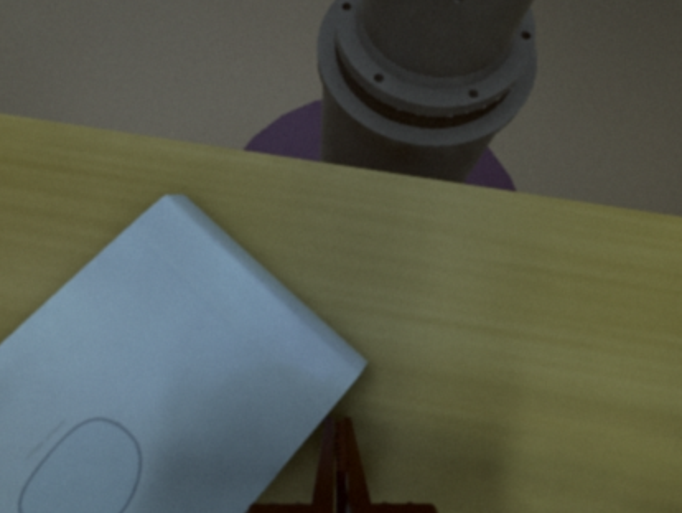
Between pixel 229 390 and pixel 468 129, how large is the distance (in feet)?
0.729

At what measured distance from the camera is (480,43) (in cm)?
22.2

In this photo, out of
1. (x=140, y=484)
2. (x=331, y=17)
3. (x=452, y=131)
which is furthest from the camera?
(x=331, y=17)

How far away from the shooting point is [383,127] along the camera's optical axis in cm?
26.9

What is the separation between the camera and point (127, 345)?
0.645 ft

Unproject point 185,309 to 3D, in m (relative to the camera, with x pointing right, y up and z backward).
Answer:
(-0.081, -0.027, -0.202)

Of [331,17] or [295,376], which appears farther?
[331,17]

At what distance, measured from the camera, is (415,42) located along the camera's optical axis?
0.224 meters

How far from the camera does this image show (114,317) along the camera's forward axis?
0.200 m

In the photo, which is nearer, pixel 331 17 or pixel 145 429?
pixel 145 429

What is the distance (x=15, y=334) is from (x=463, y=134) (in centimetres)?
28.6

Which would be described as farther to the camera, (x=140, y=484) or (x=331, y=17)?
(x=331, y=17)

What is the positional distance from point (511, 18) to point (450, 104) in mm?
53

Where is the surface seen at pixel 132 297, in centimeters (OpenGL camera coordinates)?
(-10.8, -2.1, -20.3)

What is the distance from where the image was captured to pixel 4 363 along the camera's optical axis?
7.59 inches

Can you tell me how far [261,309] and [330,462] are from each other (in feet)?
0.264

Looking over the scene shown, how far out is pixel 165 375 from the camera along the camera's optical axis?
194 mm

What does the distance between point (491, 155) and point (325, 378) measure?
65.8 cm

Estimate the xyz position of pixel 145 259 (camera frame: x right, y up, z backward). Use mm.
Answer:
(-104, -2, -208)

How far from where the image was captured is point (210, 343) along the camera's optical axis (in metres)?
0.198

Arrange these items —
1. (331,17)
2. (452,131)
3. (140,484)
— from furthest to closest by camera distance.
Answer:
(331,17) > (452,131) > (140,484)

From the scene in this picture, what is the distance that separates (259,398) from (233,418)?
1.5 centimetres

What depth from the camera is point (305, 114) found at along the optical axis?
0.745 metres
